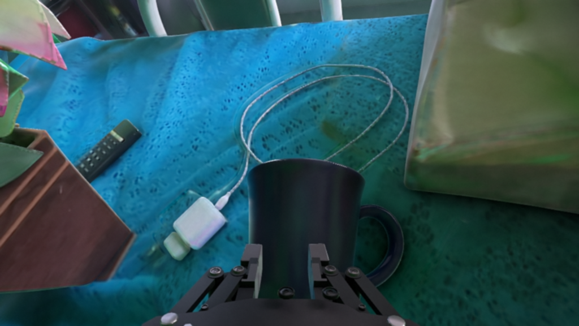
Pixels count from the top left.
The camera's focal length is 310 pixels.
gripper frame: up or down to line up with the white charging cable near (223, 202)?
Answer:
down
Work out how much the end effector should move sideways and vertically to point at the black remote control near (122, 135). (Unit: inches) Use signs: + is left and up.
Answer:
[8.9, 1.2]
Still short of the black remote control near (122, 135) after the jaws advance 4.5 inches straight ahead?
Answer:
yes
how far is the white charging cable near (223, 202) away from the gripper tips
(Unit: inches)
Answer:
6.6
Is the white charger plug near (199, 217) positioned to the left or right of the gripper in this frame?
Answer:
left
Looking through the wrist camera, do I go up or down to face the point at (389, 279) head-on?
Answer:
down
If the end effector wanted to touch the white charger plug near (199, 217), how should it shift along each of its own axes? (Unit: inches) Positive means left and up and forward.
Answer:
[3.4, -1.3, 5.3]
